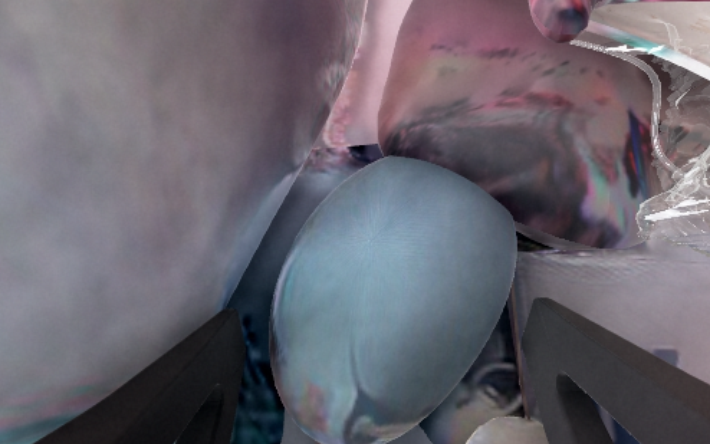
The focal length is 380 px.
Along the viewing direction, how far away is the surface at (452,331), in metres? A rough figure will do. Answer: 0.08 metres
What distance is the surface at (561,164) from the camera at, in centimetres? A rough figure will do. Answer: 8 centimetres
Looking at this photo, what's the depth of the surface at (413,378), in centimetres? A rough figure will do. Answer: 7 centimetres
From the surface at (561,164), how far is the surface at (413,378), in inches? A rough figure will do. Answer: 2 inches
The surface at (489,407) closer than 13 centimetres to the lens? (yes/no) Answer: Yes
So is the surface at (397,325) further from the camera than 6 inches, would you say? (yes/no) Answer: No
